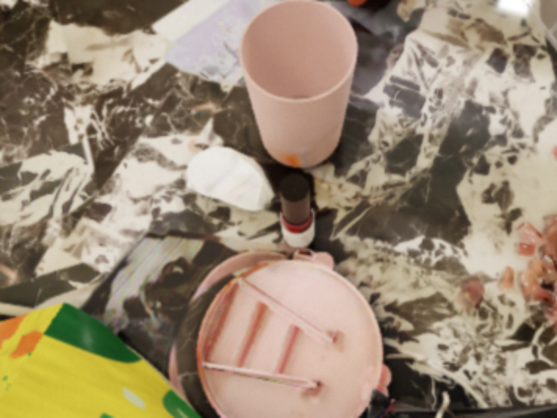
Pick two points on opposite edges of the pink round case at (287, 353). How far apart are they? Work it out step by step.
Physical span ≈ 13.9 cm
Endpoints: (202, 386), (376, 319)
Span in pixels = √((376 − 202)² + (386 − 319)²) = 186 px
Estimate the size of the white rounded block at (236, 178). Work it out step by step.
Physical span ≈ 7.1 cm
Endpoints: (189, 162), (271, 190)
Span in pixels = √((271 − 189)² + (190 − 162)²) = 87 px
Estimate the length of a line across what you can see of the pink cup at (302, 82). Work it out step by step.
Physical span ≈ 7.5 cm
Endpoints: (242, 70), (349, 92)
Span in pixels = √((349 − 242)² + (92 − 70)²) = 109 px
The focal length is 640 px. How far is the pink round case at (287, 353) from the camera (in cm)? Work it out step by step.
Depth = focal length × physical span ÷ span in pixels = 640 × 13.9 ÷ 186 = 47.8 cm
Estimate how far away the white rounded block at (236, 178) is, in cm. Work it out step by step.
Depth = focal length × physical span ÷ span in pixels = 640 × 7.1 ÷ 87 = 52.2 cm
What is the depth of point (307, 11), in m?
0.451
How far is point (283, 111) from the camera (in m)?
0.434
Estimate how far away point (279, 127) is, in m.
0.462
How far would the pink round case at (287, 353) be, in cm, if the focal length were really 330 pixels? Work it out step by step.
Depth = focal length × physical span ÷ span in pixels = 330 × 13.9 ÷ 186 = 24.7 cm
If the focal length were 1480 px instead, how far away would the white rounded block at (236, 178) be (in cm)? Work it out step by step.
Depth = focal length × physical span ÷ span in pixels = 1480 × 7.1 ÷ 87 = 120.8 cm
